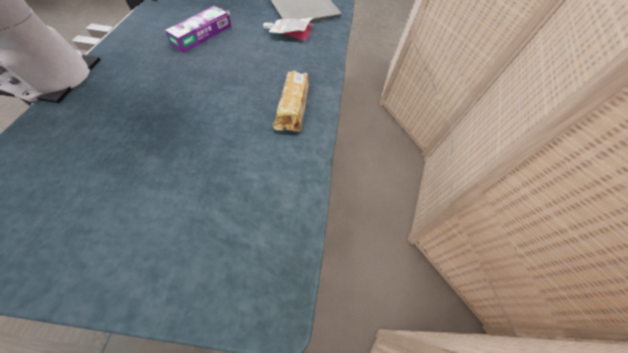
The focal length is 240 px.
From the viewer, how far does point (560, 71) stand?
600mm

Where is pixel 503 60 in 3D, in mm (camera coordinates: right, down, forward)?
(739, -452, 929)

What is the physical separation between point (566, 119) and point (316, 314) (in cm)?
104.0

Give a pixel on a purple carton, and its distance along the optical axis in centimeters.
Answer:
(185, 37), 67.4 centimeters

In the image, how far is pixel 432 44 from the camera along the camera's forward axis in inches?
46.30

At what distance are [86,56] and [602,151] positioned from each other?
1.26m

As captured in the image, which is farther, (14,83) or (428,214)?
(428,214)

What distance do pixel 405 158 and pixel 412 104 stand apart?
325 millimetres

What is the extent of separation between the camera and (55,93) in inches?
22.47

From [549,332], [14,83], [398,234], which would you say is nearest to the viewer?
[14,83]

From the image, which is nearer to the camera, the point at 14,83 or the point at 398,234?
the point at 14,83

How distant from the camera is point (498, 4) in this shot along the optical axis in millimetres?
880

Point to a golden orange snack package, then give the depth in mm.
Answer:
(298, 89), 591 mm

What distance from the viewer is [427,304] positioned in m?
1.08

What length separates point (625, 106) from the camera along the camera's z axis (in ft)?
1.49

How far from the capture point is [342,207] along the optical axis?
129.3 centimetres

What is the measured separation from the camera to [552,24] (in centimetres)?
72.4

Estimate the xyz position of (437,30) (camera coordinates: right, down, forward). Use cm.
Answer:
(58.1, -68.8, 112.7)

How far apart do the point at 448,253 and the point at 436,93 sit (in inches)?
31.74
